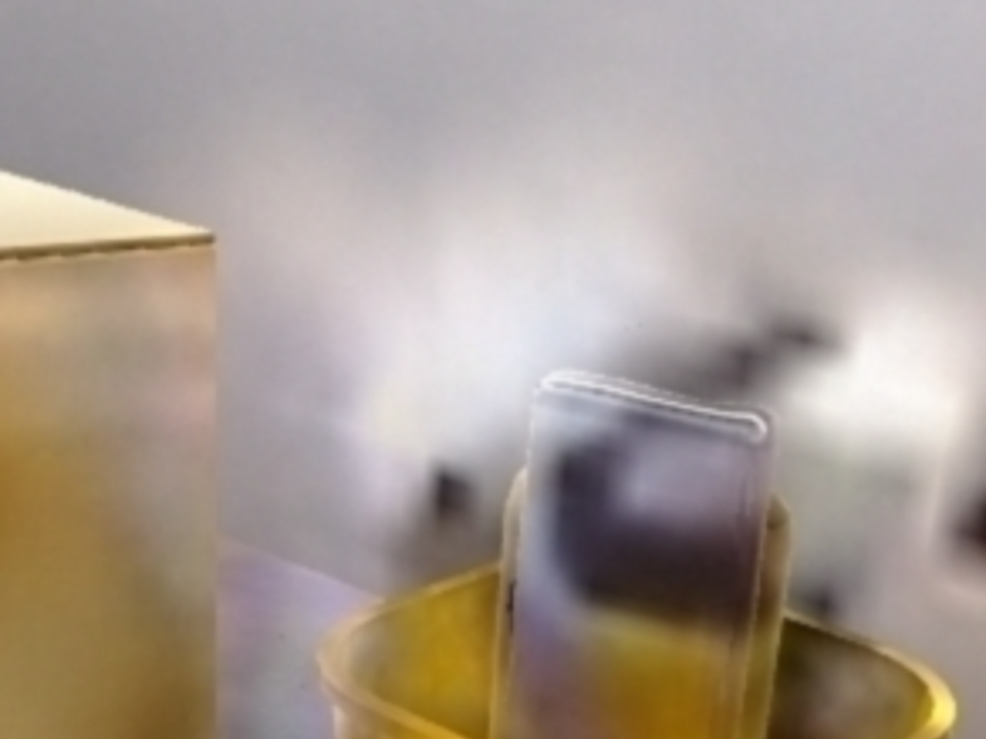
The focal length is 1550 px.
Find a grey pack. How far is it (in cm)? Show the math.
Position in the image: (660, 622)
Opposite edges: (517, 580), (756, 614)
Span in pixels = sqrt((756 - 517)^2 + (614 - 580)^2) = 241 px
Physical span: about 7.1 cm
Distance from the camera = focal length * physical span / span in pixels = 1550 * 7.1 / 241 = 45.7 cm
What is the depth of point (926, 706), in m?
0.495
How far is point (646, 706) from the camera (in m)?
0.444
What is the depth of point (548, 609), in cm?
44.7
